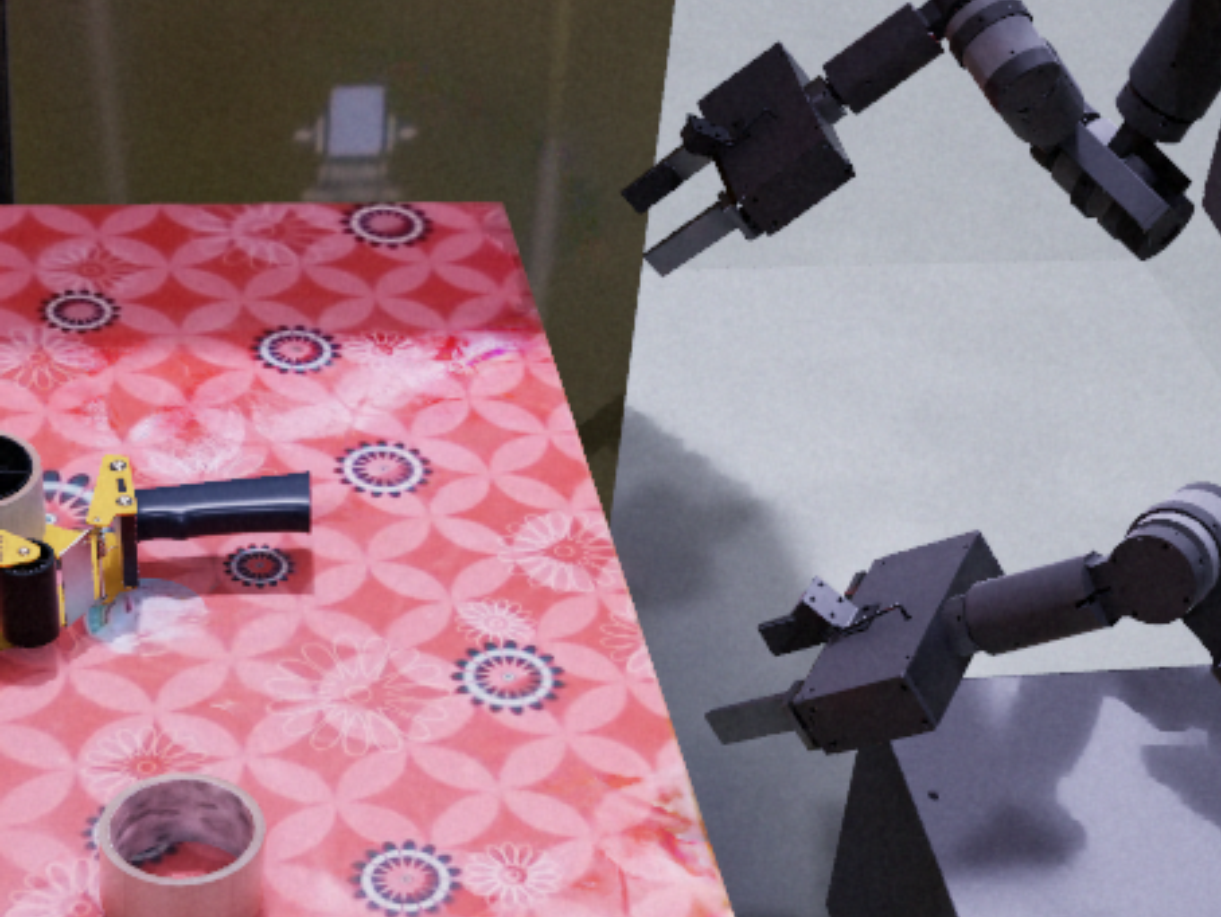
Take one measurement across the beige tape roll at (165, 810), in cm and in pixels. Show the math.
Real size ≈ 8.4 cm
Edge pixels: (100, 860), (262, 860)
Apparent size = 262 - 100 = 162 px
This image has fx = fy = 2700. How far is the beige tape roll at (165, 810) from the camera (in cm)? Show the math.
Distance from the camera = focal length * real size / apparent size = 2700 * 8.4 / 162 = 140.0 cm
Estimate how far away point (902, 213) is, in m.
3.674
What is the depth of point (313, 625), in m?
1.668
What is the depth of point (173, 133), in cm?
233.5
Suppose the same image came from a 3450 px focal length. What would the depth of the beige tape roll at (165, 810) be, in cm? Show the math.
Distance from the camera = focal length * real size / apparent size = 3450 * 8.4 / 162 = 178.9 cm
